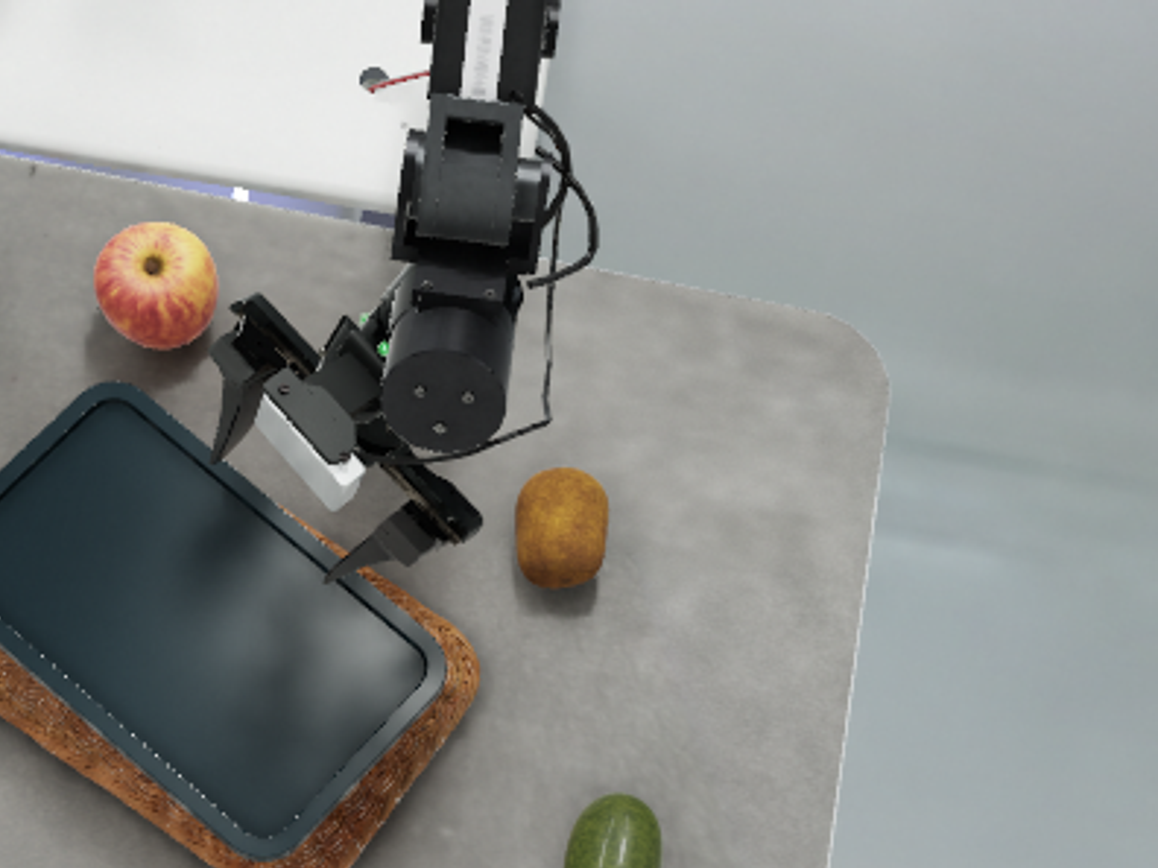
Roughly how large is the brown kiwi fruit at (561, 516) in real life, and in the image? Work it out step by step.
Physical size ≈ 7.2 cm
Opposite edges: (561, 467), (561, 587)
Size in pixels = 587 - 467 = 120 px
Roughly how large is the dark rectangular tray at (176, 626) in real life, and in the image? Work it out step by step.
Physical size ≈ 27.2 cm
Opposite edges: (10, 462), (367, 774)
Size in pixels = √((367 - 10)² + (774 - 462)²) = 474 px
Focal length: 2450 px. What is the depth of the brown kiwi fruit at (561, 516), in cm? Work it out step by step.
Distance from the camera = focal length · physical size / size in pixels = 2450 · 7.2 / 120 = 147.0 cm
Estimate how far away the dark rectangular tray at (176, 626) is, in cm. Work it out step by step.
Distance from the camera = focal length · physical size / size in pixels = 2450 · 27.2 / 474 = 140.6 cm
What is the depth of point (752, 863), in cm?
143.6
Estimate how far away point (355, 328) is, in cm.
125.2
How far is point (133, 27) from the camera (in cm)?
156.9
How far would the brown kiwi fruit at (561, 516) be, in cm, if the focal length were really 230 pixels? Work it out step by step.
Distance from the camera = focal length · physical size / size in pixels = 230 · 7.2 / 120 = 13.8 cm
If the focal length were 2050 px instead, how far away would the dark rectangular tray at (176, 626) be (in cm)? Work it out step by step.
Distance from the camera = focal length · physical size / size in pixels = 2050 · 27.2 / 474 = 117.6 cm
